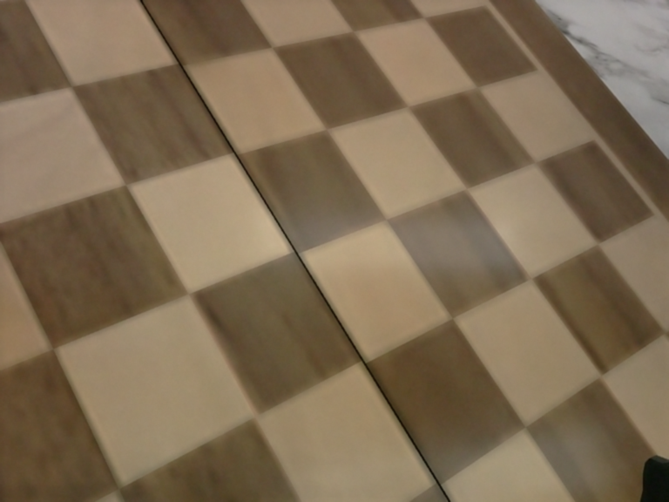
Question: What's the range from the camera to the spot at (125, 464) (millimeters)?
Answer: about 138 mm

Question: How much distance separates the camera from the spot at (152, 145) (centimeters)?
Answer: about 17.6 cm

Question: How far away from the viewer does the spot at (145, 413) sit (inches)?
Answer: about 5.7 in

